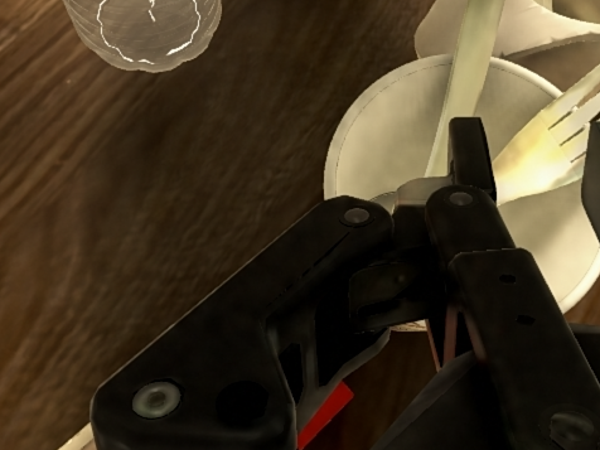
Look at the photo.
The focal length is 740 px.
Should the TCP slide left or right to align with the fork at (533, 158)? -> My answer: right.
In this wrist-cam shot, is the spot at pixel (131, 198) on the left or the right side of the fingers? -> It's left for the spot at pixel (131, 198).
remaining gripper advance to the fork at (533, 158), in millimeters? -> 58 millimeters.
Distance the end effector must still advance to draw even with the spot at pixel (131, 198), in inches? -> It's 4.5 inches.
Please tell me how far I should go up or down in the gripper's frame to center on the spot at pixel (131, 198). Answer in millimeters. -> You'd move 78 millimeters down.
